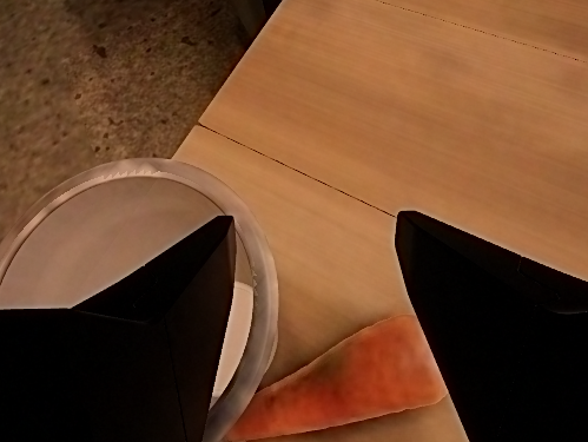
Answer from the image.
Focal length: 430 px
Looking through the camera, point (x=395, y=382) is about 19 centimetres away.
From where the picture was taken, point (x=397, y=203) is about 26 centimetres away.
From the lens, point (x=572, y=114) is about 26 centimetres away.
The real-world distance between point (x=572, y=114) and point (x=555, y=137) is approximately 2 centimetres.
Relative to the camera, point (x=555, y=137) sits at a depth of 26 centimetres.
